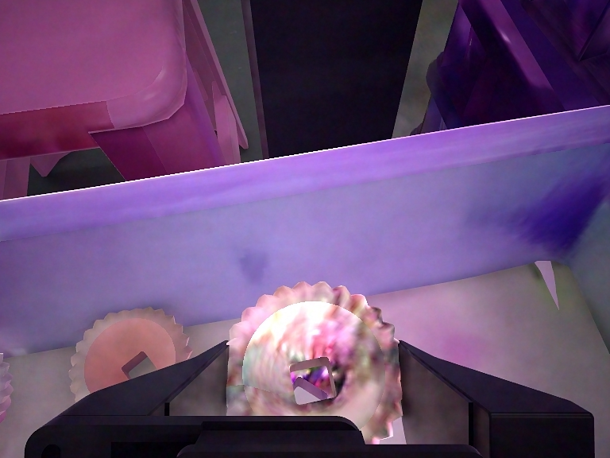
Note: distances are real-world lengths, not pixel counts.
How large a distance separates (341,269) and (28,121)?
0.965 feet

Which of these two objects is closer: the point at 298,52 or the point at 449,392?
the point at 449,392

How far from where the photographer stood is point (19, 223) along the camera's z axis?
213 millimetres

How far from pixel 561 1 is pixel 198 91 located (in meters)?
0.32

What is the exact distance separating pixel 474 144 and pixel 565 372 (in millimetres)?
145

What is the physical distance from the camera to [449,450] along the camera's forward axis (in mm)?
83

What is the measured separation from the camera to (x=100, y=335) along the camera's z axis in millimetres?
272

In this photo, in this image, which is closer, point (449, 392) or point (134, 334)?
point (449, 392)

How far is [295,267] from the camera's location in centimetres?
27.0

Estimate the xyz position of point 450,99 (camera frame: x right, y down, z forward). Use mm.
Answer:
(139, -123, 500)

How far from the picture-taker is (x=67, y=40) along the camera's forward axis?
45.1 cm

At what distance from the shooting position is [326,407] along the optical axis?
17.6 cm

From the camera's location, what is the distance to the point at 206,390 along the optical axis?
0.458ft

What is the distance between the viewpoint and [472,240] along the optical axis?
0.28 metres

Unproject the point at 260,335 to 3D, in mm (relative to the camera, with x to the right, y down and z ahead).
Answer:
(-15, 36, 175)

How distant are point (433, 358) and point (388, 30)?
36.5cm

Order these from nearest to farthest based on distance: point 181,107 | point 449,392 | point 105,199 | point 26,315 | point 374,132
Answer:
point 449,392, point 105,199, point 26,315, point 181,107, point 374,132

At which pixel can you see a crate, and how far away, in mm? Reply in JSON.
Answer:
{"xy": [546, 271], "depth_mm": 310}
